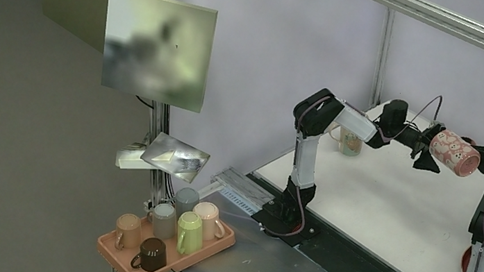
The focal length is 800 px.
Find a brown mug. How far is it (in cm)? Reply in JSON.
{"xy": [157, 260], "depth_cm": 224.8}
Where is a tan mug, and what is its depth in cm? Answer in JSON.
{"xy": [127, 224], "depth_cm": 231.6}
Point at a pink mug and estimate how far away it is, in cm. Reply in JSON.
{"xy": [457, 148], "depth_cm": 220.9}
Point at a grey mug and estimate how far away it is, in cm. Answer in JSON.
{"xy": [165, 216], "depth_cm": 233.9}
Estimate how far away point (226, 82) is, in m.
2.497
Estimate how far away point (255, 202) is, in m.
2.571
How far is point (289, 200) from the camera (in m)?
2.449
